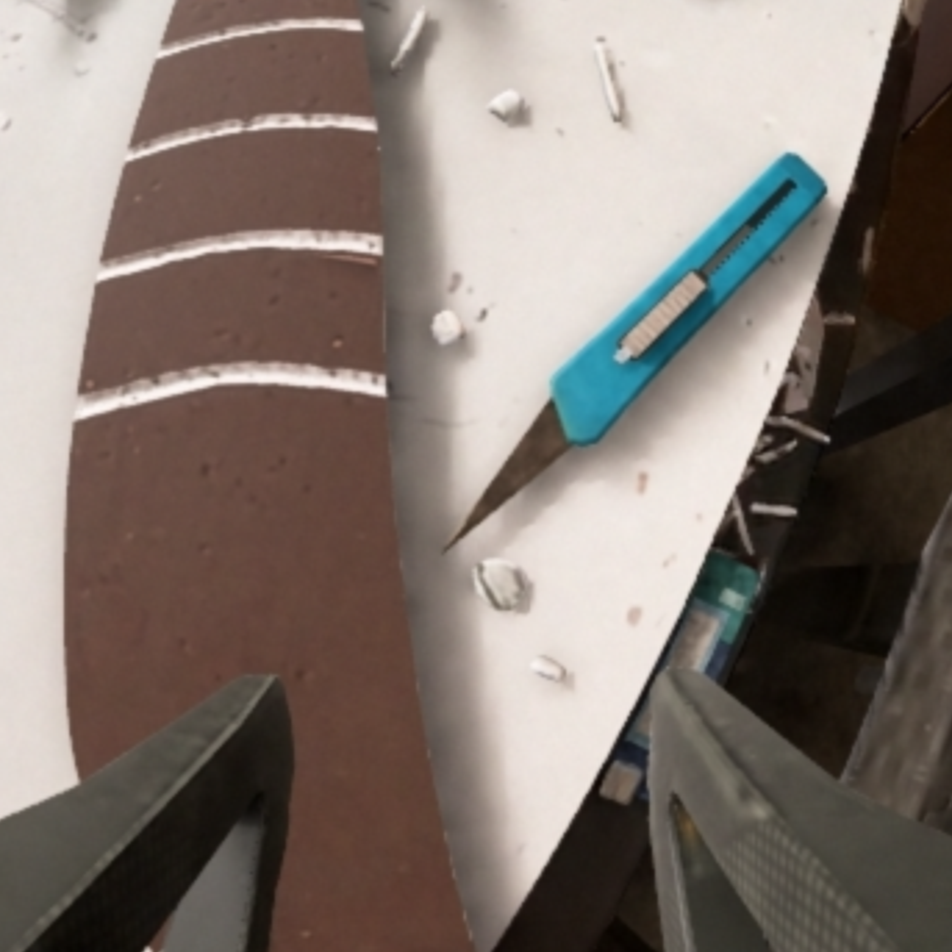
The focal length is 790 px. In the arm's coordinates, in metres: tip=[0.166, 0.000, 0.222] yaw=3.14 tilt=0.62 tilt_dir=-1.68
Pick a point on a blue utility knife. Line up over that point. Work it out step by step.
Blue utility knife: at (764, 209)
Spot straight below the gripper: (435, 644)
Offset right in the image ≈ 0.117 m
Offset up in the image ≈ 0.149 m
Image right, in the arm's axes = (cos(yaw), sin(yaw)) = (cos(3.14), sin(3.14)) = (-1.000, 0.002)
Image up, in the arm's axes = (-sin(yaw), cos(yaw)) = (-0.002, -1.000)
Move = offset right × image right + offset up × image up = 0.117 × (-1.000, 0.002) + 0.149 × (-0.002, -1.000) = (-0.117, -0.149) m
New position = tip + move = (0.166, 0.000) + (-0.117, -0.149) = (0.049, -0.149) m
Distance to move = √((-0.117)² + (-0.149)²) = 0.189 m
Lined up already (within 0.02 m)? 0.189 ≥ 0.02, so no
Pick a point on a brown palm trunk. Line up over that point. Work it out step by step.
Brown palm trunk: at (270, 575)
Spot straight below the gripper: (435, 644)
Offset right in the image ≈ -0.049 m
Offset up in the image ≈ 0.020 m
Image right, in the arm's axes = (cos(yaw), sin(yaw)) = (cos(3.14), sin(3.14)) = (-1.000, 0.002)
Image up, in the arm's axes = (-sin(yaw), cos(yaw)) = (-0.002, -1.000)
Move = offset right × image right + offset up × image up = -0.049 × (-1.000, 0.002) + 0.020 × (-0.002, -1.000) = (0.049, -0.020) m
New position = tip + move = (0.166, 0.000) + (0.049, -0.020) = (0.215, -0.020) m
Distance to move = √(0.049² + (-0.020)²) = 0.053 m
Lined up already (within 0.02 m)? 0.053 ≥ 0.02, so no
